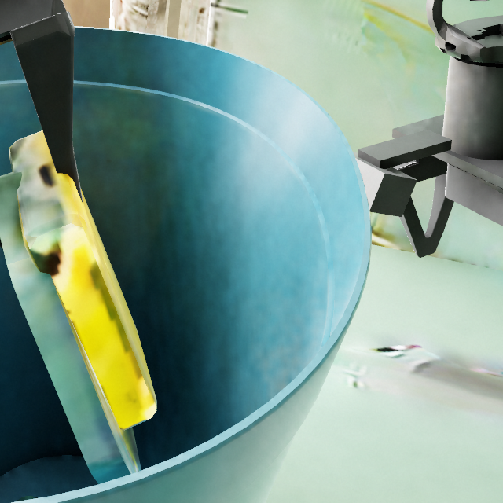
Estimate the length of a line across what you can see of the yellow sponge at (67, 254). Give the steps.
Real span: about 12.4 cm
Endpoints: (21, 138), (135, 425)
Span in pixels = sqrt((135 - 21)^2 + (425 - 138)^2) = 309 px
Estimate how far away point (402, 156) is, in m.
0.404
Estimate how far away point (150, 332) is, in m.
0.420
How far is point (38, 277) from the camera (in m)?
0.250
